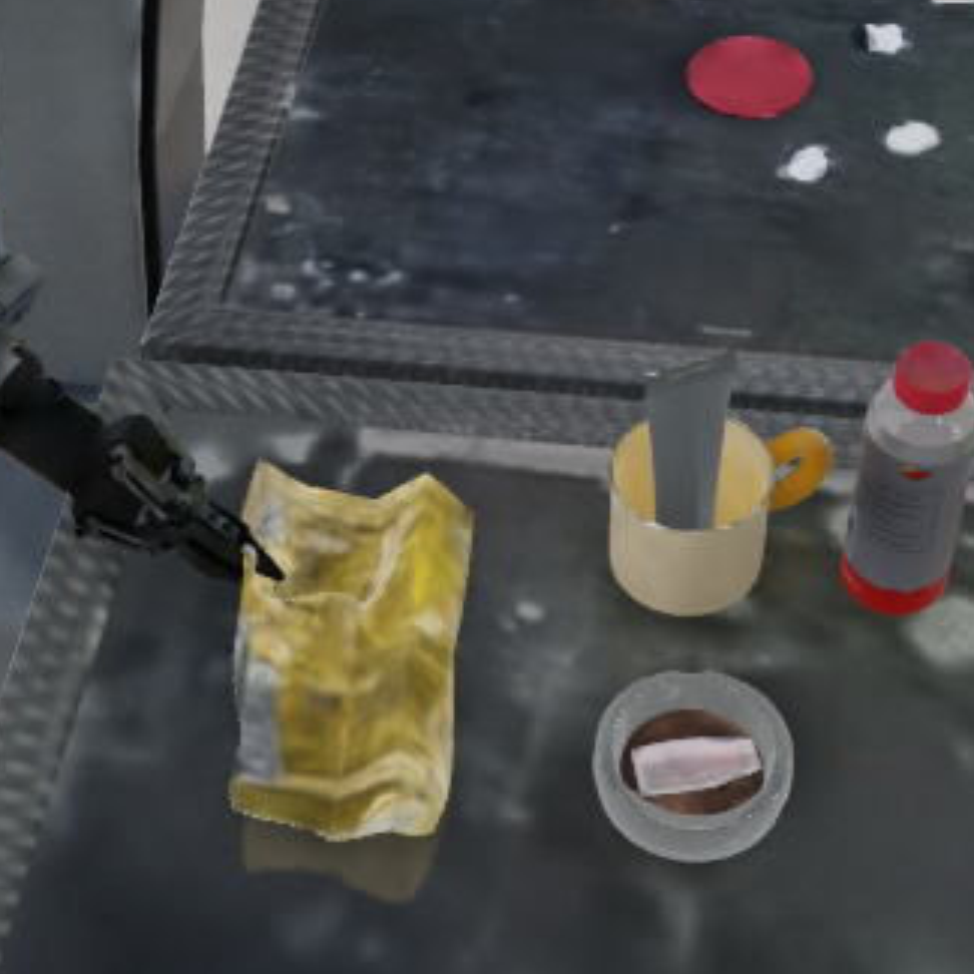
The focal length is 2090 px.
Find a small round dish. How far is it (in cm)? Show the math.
Position in the image: (707, 810)
Edge pixels: (592, 766), (792, 766)
Apparent size = 792 − 592 = 200 px
Actual size ≈ 10.5 cm
Distance = focal length × actual size / apparent size = 2090 × 10.5 / 200 = 109.7 cm
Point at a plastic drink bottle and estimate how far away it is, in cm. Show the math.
Position in the image: (891, 527)
Edge pixels: (854, 490), (961, 508)
Apparent size = √((961 − 854)² + (508 − 490)²) = 109 px
Actual size ≈ 5.8 cm
Distance = focal length × actual size / apparent size = 2090 × 5.8 / 109 = 111.2 cm
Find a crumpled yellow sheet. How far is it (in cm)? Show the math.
Position in the image: (377, 644)
Edge pixels: (234, 645), (453, 664)
Apparent size = √((453 − 234)² + (664 − 645)²) = 220 px
Actual size ≈ 12.6 cm
Distance = focal length × actual size / apparent size = 2090 × 12.6 / 220 = 119.7 cm
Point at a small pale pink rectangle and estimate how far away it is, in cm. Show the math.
Position in the image: (683, 774)
Edge pixels: (634, 772), (757, 754)
Apparent size = √((757 − 634)² + (772 − 754)²) = 124 px
Actual size ≈ 6.7 cm
Distance = focal length × actual size / apparent size = 2090 × 6.7 / 124 = 112.9 cm
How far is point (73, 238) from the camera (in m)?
1.678
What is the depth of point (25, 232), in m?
1.683
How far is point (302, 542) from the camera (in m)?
1.246
